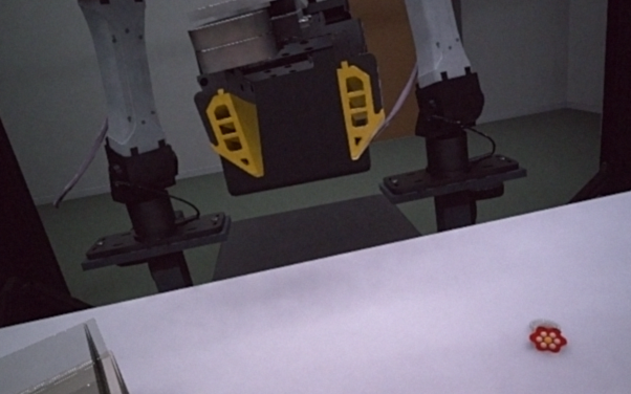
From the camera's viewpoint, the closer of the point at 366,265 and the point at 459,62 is the point at 366,265.
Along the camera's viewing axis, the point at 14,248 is 1390 mm out.
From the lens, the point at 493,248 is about 474 mm away.
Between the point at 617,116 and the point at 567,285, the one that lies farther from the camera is the point at 617,116.
